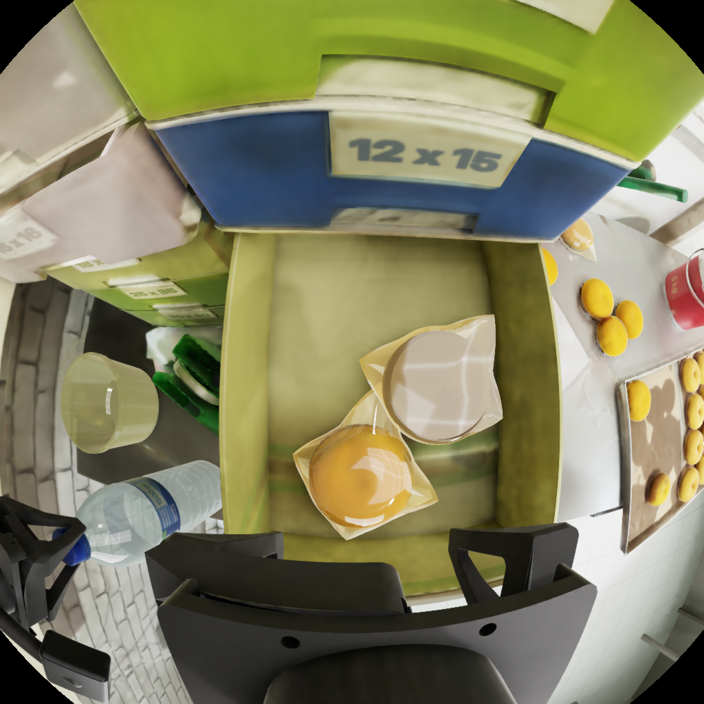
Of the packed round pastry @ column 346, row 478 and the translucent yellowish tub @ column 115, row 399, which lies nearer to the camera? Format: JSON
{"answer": "packed round pastry"}
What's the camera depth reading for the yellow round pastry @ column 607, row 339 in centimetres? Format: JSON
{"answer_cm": 44.7}
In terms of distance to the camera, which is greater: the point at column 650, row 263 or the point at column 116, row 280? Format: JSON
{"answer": "point at column 650, row 263"}
